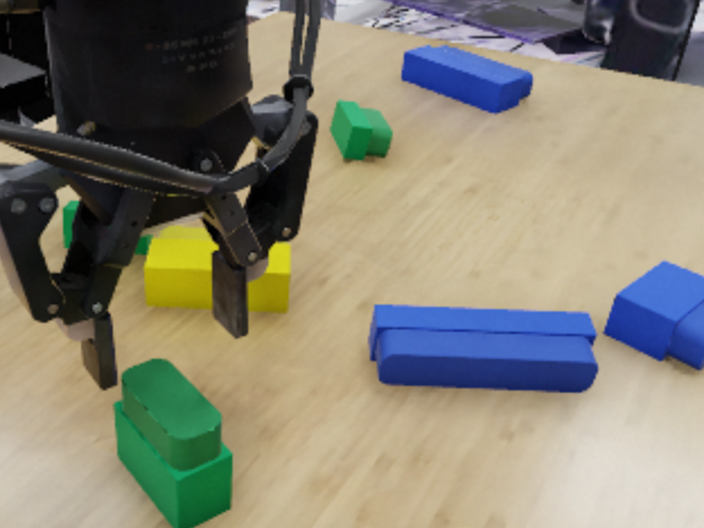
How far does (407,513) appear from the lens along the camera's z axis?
0.419 meters

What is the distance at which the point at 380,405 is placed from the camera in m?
0.486

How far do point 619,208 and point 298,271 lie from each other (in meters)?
0.285

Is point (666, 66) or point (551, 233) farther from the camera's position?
point (666, 66)

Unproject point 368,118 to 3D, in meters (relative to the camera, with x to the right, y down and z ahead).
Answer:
(0.012, -0.131, 0.777)

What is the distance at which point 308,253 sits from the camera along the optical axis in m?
0.622

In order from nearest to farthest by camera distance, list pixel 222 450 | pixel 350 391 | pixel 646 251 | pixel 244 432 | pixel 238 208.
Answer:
pixel 238 208
pixel 222 450
pixel 244 432
pixel 350 391
pixel 646 251

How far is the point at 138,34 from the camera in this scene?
0.857ft

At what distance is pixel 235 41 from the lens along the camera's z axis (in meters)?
0.283

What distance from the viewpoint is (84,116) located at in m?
0.279

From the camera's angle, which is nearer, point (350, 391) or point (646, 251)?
point (350, 391)

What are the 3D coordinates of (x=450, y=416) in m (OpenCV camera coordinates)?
(0.054, 0.087, 0.485)

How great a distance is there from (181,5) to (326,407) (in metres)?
0.276

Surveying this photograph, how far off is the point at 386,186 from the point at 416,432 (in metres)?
0.303

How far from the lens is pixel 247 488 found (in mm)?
419

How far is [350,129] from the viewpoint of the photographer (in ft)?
2.460

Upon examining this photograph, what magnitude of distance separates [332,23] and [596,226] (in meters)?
0.558

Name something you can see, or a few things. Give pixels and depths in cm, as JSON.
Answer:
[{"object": "long blue toy block", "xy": [547, 366], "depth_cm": 49.9}, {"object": "small blue toy block", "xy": [671, 323], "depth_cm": 53.7}, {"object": "green block", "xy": [154, 407], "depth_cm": 37.8}]
